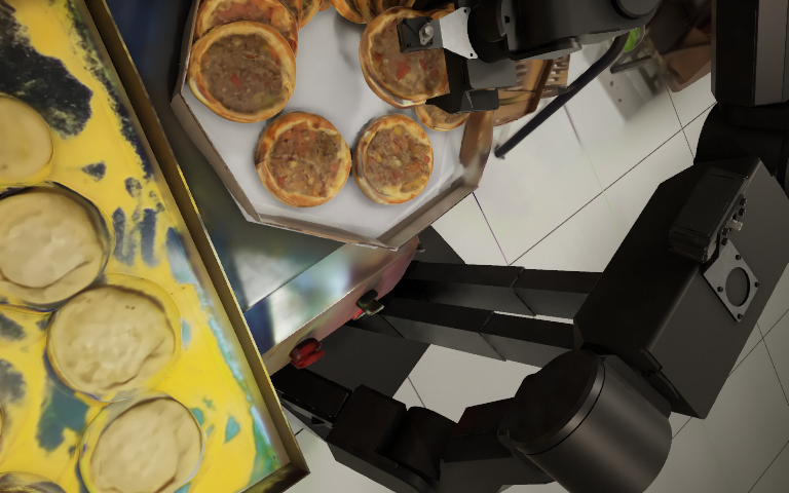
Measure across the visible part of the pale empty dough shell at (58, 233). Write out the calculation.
Real size ≈ 11.5 cm
Edges: (58, 182), (58, 309)
Size in the image = 309 − 182 = 127 px
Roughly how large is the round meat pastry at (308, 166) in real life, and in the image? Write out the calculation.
Real size ≈ 10.4 cm
Edges: (268, 125), (336, 194)
Size in the image = √((336 − 268)² + (194 − 125)²) = 97 px
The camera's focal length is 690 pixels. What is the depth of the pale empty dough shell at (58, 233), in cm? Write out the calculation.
Distance from the camera = focal length × real size / size in the image = 690 × 11.5 / 127 = 62.5 cm
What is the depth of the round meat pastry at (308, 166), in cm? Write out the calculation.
Distance from the camera = focal length × real size / size in the image = 690 × 10.4 / 97 = 74.0 cm
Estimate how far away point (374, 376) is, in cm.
175.6
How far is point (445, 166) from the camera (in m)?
0.840
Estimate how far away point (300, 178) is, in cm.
73.5
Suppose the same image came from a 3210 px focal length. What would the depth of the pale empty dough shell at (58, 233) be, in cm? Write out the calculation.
Distance from the camera = focal length × real size / size in the image = 3210 × 11.5 / 127 = 290.7 cm
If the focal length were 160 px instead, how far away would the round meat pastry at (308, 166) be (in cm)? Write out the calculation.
Distance from the camera = focal length × real size / size in the image = 160 × 10.4 / 97 = 17.2 cm
